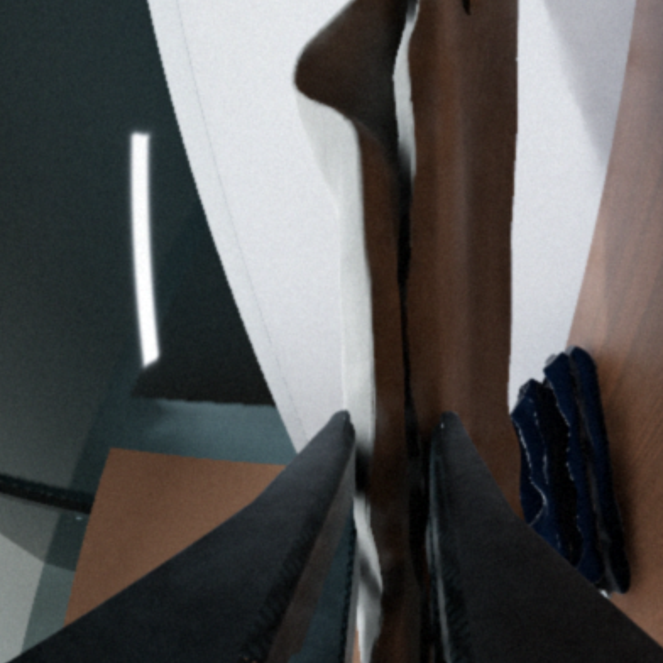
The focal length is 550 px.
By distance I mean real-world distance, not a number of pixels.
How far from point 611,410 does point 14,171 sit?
73.1 centimetres

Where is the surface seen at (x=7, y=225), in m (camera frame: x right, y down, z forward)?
(-0.468, -0.134, 0.684)

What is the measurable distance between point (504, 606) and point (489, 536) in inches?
0.48

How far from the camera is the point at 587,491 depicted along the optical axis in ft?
1.338

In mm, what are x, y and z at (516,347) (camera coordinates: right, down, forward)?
(221, 21, 632)

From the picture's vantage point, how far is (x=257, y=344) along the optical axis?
2.262ft

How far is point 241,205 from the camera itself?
52.7 centimetres

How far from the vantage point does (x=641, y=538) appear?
1.145ft

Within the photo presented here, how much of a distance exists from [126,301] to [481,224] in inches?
24.58

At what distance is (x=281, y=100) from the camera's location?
0.434 meters

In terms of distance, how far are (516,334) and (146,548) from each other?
27.96 inches

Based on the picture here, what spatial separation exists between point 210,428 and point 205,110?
682mm

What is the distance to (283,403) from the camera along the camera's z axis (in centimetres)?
78.8

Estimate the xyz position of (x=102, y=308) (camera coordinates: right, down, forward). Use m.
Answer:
(-0.348, -0.027, 0.786)

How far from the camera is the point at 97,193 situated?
0.619 meters

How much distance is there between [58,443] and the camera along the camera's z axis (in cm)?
121.8

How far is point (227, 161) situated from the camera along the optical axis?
1.607 feet

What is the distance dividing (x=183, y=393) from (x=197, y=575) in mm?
915
